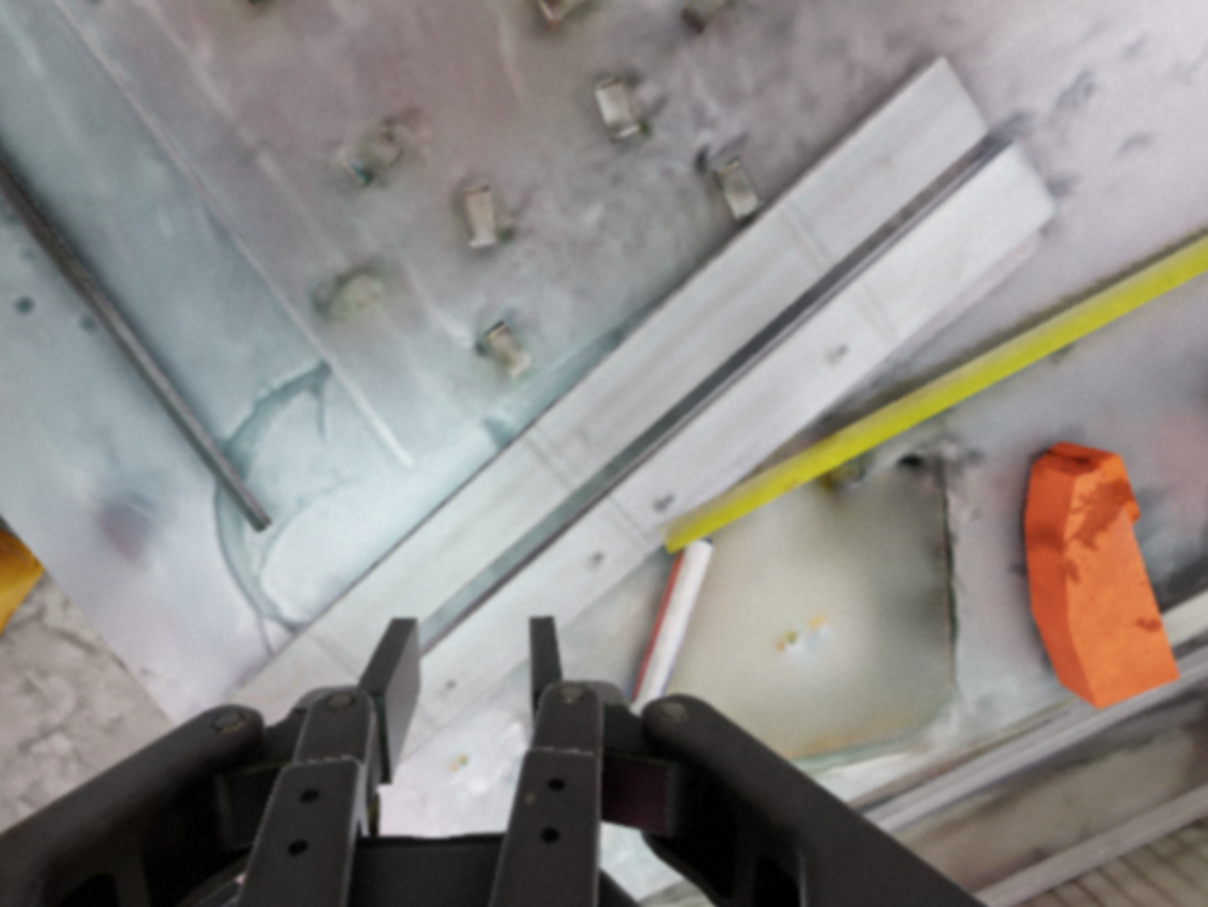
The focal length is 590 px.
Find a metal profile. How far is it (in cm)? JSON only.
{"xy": [541, 462], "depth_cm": 18.9}
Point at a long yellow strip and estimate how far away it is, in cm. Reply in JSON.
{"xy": [1131, 294], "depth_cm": 18.5}
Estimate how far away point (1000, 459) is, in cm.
20.4
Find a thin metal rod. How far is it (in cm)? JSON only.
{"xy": [164, 397], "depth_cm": 18.6}
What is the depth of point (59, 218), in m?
0.179
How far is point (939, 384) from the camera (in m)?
0.189
